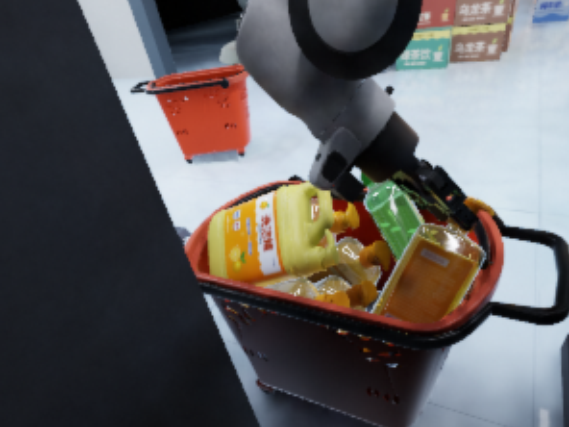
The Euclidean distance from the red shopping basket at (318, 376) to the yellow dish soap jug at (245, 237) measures 264 millimetres.
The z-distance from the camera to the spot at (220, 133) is 1939 millimetres.
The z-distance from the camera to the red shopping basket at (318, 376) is 577 millimetres.
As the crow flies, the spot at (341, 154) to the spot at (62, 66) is 287 millimetres.
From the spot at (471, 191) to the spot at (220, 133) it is 1202 millimetres.
